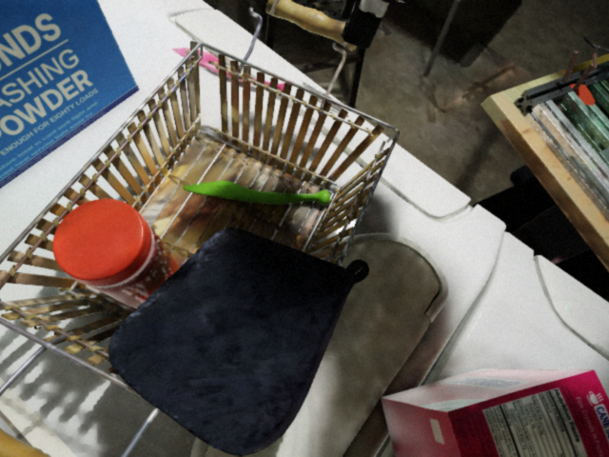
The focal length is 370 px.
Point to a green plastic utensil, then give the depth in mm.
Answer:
[269,198], 437 mm

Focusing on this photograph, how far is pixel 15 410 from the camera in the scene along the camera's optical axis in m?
0.34

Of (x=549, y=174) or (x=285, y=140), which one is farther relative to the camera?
(x=549, y=174)

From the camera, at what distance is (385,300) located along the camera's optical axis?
40.6 centimetres

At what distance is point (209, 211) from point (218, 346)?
18.8 centimetres

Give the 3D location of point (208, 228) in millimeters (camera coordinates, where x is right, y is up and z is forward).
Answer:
(-108, -1, 431)

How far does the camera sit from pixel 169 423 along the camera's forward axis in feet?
1.17

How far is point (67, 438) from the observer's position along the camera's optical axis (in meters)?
0.35

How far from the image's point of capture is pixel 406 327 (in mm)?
397

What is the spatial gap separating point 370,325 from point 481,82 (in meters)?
1.87

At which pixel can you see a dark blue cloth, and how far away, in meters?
[268, 331], 0.291 meters

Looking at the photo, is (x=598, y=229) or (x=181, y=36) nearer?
(x=181, y=36)

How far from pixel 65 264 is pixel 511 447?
327 millimetres

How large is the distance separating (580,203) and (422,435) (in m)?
0.58

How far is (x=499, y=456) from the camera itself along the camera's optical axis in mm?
230

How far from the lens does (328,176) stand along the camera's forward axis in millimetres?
474

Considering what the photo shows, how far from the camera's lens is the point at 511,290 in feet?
1.46

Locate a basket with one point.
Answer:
(185, 245)

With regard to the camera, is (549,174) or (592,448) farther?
(549,174)

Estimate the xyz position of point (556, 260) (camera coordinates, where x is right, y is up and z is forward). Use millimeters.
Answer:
(533, -67, 761)
